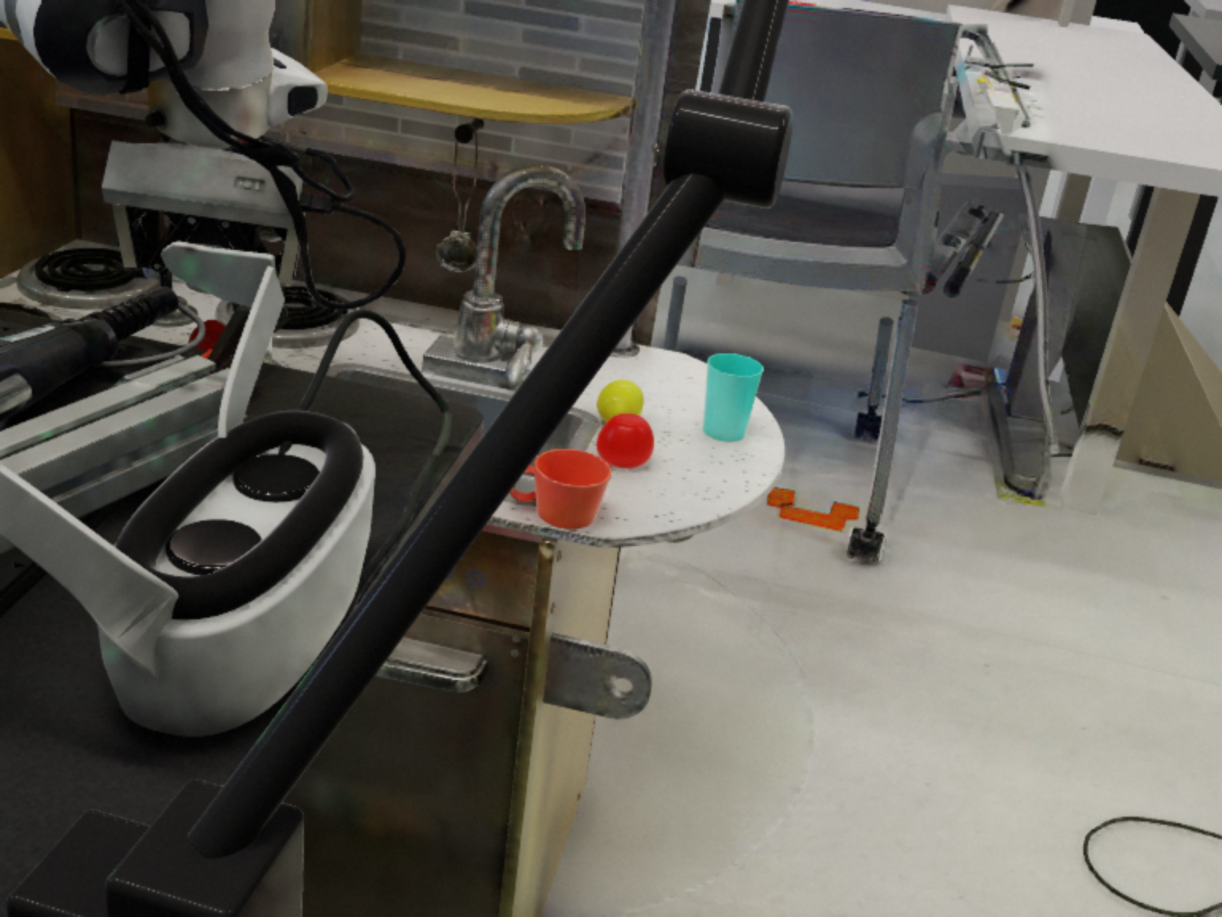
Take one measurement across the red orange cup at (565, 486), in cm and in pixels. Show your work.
Real size: about 6.5 cm
Edge pixels: (542, 519), (590, 453)
Size in the image = sqrt((590 - 542)^2 + (519 - 453)^2) = 82 px
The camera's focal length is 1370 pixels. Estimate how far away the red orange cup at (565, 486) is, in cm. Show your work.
Depth = focal length * real size / size in the image = 1370 * 6.5 / 82 = 108.6 cm
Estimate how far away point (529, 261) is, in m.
1.357
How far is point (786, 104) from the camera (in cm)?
182.9
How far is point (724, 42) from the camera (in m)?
1.821
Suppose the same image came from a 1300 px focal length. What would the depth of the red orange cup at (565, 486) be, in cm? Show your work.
Depth = focal length * real size / size in the image = 1300 * 6.5 / 82 = 103.0 cm
